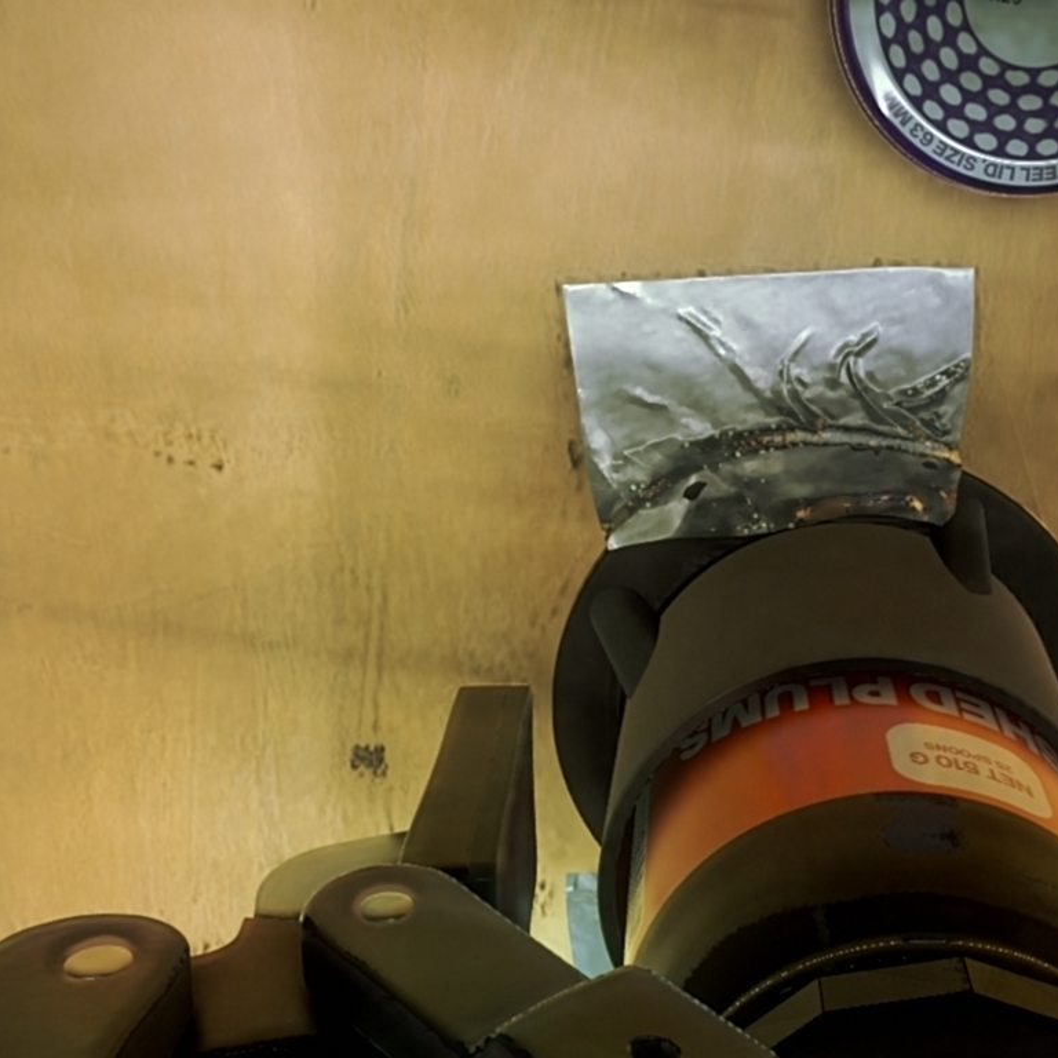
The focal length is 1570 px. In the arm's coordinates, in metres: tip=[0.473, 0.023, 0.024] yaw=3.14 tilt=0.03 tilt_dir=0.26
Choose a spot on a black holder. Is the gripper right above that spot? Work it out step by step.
Black holder: at (769, 601)
Spot straight below the gripper: (841, 436)
Gap right in the picture ≈ -0.014 m
Gap up in the picture ≈ -0.017 m
Picture right, in the arm's axes = (cos(yaw), sin(yaw)) = (cos(3.14), sin(3.14)) = (-1.000, 0.002)
Picture up, in the arm's axes = (-sin(yaw), cos(yaw)) = (-0.002, -1.000)
Move = gap right × picture right + gap up × picture up = -0.014 × (-1.000, 0.002) + (-0.017) × (-0.002, -1.000) = (0.014, 0.017) m
Goal = tip + move = (0.473, 0.023) + (0.014, 0.017) = (0.487, 0.040) m
Distance to move = √(0.014² + 0.017²) = 0.022 m
Lined up (within 0.02 m)? 0.022 ≥ 0.02, so no
